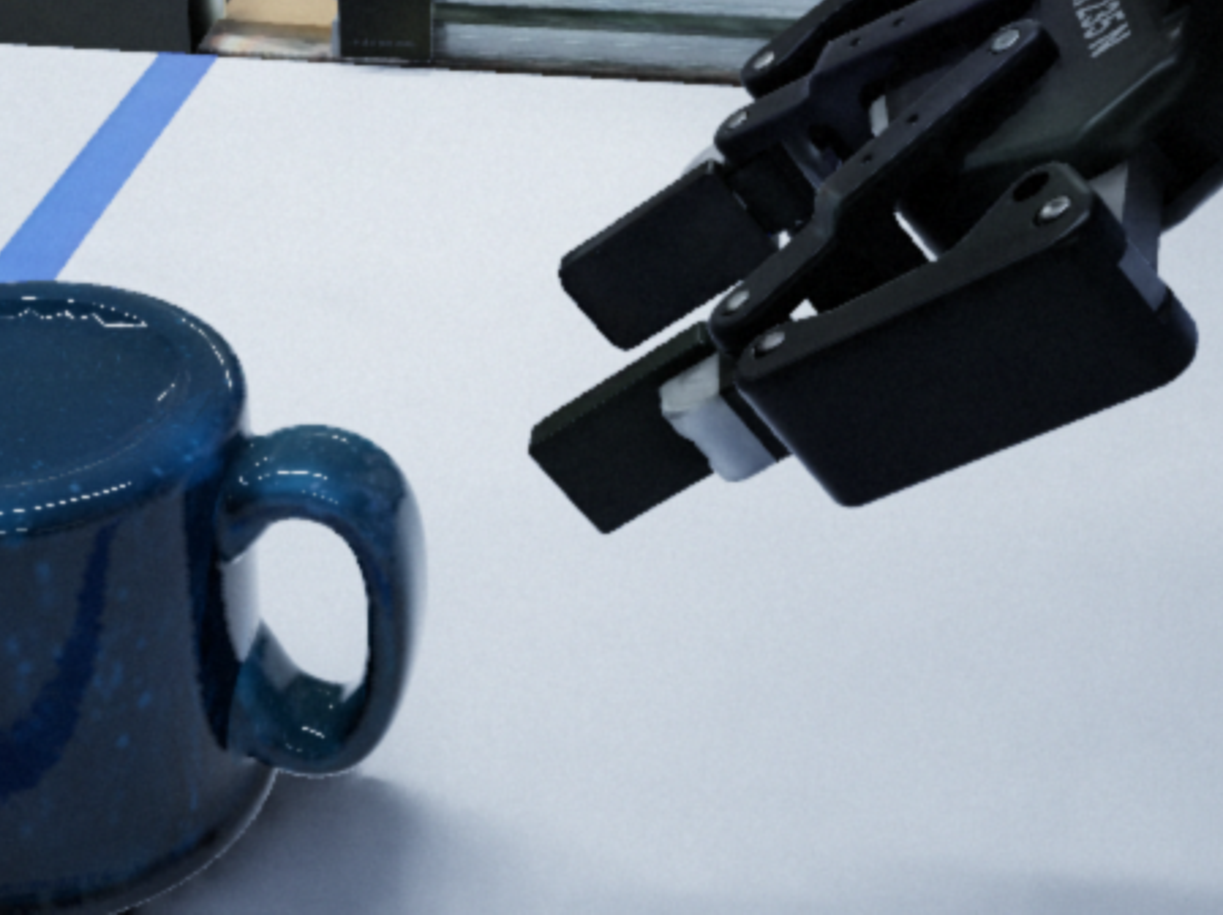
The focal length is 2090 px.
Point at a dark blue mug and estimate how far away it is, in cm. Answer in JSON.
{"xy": [74, 592], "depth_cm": 37.4}
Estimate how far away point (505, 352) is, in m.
0.605
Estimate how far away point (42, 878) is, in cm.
40.0
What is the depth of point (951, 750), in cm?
45.1
